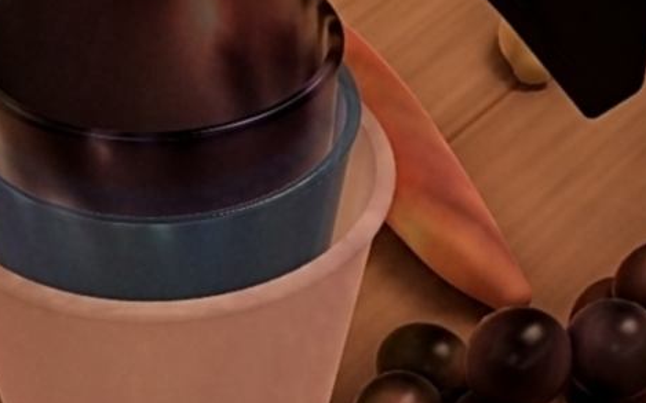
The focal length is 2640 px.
From where the picture was taken, the point at x=193, y=102 is about 55.2 centimeters away.
The point at x=80, y=142 sits 48.1 centimeters from the camera.
Looking through the camera, the point at x=586, y=110 is about 49.5 centimeters away.
From the viewpoint of this photo, the point at x=548, y=43 is 48.6 centimeters away.
The camera's distance to the point at x=342, y=202 comes out to 54.9 centimeters.
